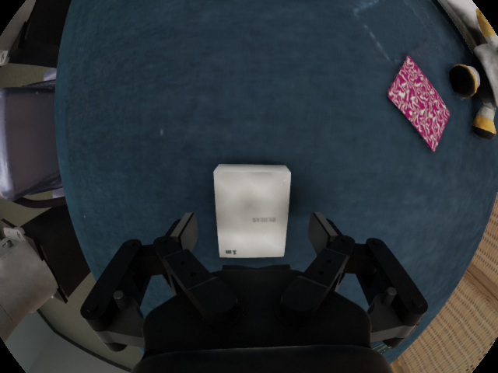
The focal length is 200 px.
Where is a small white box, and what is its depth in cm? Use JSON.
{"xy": [247, 205], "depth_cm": 14.6}
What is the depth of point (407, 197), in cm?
17.0
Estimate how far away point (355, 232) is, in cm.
18.3
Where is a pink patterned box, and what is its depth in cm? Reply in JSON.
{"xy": [420, 110], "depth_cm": 13.6}
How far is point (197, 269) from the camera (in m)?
0.074
